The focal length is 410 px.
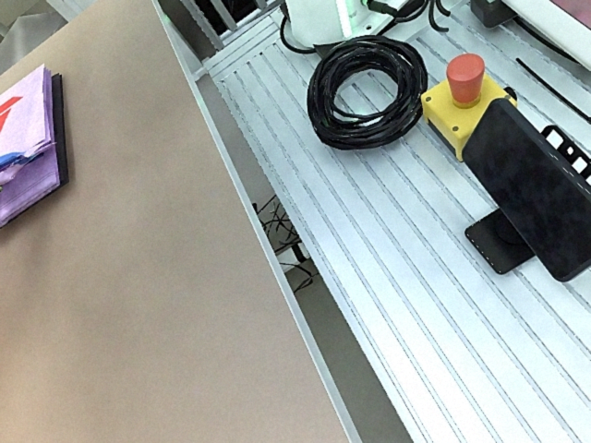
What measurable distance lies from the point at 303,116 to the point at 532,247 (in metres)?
0.344

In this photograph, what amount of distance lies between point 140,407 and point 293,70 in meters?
0.499

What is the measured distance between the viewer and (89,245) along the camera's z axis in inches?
16.68

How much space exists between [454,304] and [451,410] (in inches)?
3.79

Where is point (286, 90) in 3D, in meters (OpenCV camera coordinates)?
(-0.013, -0.196, 0.614)

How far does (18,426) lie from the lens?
1.193ft

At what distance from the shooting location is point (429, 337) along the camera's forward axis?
401 mm

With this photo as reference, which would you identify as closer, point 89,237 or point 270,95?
point 89,237

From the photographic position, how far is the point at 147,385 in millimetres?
330

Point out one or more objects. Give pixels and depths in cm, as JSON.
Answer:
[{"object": "phone", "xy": [541, 209], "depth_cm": 32.4}]

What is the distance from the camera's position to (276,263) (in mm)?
346

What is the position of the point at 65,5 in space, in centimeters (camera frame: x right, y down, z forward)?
(-81.4, -76.5, 144.2)

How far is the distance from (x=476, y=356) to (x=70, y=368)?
371mm

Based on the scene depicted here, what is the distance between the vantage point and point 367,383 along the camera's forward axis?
108.0 cm

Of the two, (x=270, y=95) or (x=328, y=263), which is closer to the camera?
(x=328, y=263)

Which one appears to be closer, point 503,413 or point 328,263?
point 503,413

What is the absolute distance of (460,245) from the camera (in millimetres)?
425

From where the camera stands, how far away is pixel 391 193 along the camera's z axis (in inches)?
18.68
